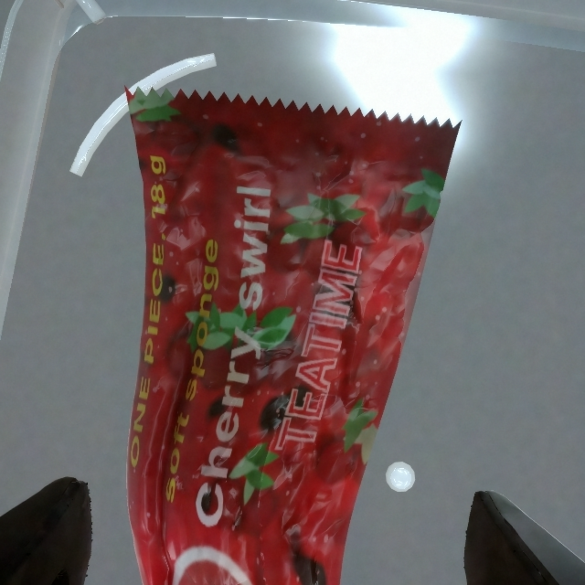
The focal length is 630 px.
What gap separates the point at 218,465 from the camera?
10.6cm

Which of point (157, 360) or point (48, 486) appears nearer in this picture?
point (48, 486)

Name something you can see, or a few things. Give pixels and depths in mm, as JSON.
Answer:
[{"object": "red wrapper", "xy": [248, 483], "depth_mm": 105}]

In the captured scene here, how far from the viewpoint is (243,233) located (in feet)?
0.362

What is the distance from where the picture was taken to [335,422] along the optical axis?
107 millimetres

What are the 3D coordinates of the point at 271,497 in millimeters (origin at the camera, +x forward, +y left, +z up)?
(104, 4, -34)

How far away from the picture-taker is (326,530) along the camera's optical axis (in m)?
0.106

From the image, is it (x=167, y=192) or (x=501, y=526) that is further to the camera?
(x=167, y=192)

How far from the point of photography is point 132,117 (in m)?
0.110

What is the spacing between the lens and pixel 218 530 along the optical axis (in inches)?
4.14

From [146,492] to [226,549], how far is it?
0.017 m

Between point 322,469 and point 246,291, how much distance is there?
1.29 inches

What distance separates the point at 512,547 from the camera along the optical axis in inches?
2.97

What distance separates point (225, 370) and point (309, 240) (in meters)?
0.027

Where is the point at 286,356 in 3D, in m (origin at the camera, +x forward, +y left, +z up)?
(0.109, 0.001, -0.011)

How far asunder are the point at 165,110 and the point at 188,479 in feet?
0.209

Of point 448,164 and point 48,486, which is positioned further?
point 448,164

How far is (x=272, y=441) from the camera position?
4.13 inches
